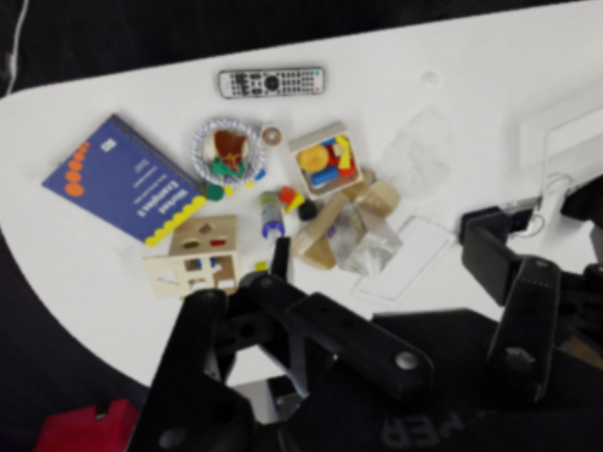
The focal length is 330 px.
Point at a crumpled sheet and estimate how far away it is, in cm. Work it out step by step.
Pixel: (403, 166)
Endpoints: (392, 182), (449, 134)
Size in the image = sqrt((449 - 392)**2 + (182 - 134)**2) = 75 px
Real size ~ 18.4 cm
Distance from the camera = focal length * real size / size in the image = 330 * 18.4 / 75 = 81.0 cm
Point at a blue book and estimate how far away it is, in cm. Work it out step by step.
Pixel: (117, 192)
Endpoints: (102, 220), (159, 150)
Size in the image = sqrt((159 - 102)**2 + (220 - 150)**2) = 90 px
Real size ~ 19.3 cm
Distance from the camera = focal length * real size / size in the image = 330 * 19.3 / 90 = 70.8 cm
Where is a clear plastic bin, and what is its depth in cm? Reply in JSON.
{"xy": [563, 139], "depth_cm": 89.9}
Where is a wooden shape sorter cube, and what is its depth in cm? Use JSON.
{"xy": [182, 272], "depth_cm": 71.5}
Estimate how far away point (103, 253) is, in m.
0.80
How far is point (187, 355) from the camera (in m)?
0.08
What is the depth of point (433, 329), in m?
0.09
